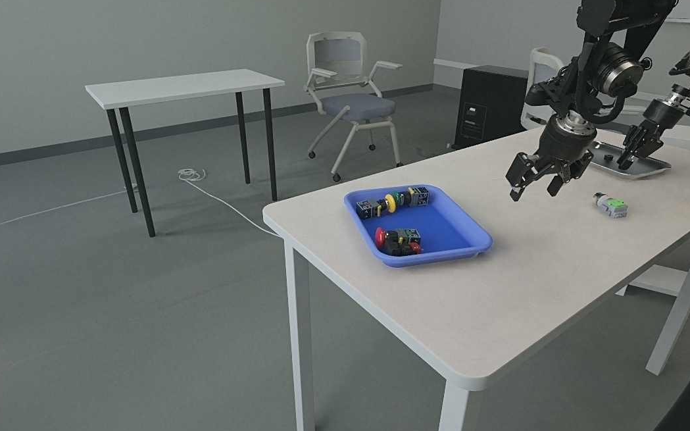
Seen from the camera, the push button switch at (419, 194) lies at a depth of 37.2 inches.
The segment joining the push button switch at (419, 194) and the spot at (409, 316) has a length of 14.3 inches.
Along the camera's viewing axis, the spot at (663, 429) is 33.0 inches out.
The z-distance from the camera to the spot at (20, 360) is 60.4 inches.
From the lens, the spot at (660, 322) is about 68.3 inches away.
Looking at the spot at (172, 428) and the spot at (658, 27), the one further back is the spot at (172, 428).
